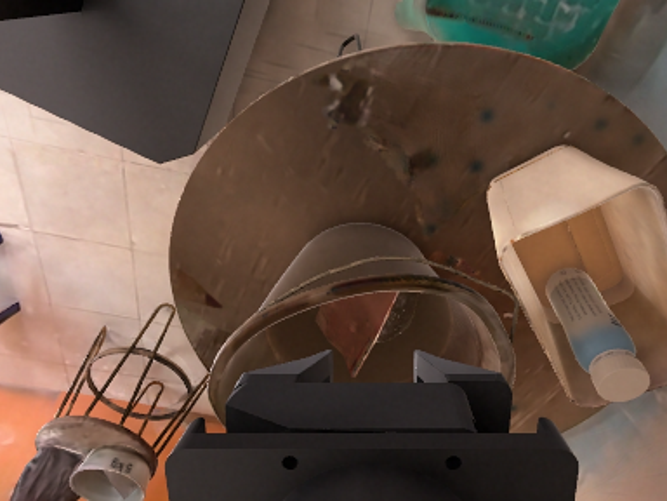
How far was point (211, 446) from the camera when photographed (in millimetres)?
111

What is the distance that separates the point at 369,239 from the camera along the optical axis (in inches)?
16.01

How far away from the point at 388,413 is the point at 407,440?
1.3 centimetres

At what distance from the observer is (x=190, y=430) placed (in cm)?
11.8

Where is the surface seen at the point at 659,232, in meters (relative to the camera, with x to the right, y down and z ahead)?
(0.234, -0.013, 0.294)

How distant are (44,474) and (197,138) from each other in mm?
1009

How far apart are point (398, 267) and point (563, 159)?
17.2 cm

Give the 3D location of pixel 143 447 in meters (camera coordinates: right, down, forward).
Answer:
(-0.518, 0.544, 1.265)

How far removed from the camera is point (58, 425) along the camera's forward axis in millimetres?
1242

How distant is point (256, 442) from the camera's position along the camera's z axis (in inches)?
4.37

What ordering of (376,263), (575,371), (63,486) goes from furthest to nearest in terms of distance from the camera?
(63,486) > (575,371) > (376,263)

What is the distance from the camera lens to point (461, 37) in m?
0.60

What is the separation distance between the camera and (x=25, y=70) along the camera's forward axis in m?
0.94

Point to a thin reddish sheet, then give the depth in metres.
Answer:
(370,341), 0.433 metres

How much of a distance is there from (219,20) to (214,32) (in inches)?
0.97

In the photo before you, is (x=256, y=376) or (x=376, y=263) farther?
(x=376, y=263)

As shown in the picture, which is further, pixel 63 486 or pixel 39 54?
pixel 63 486

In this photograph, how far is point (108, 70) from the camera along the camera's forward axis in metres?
0.92
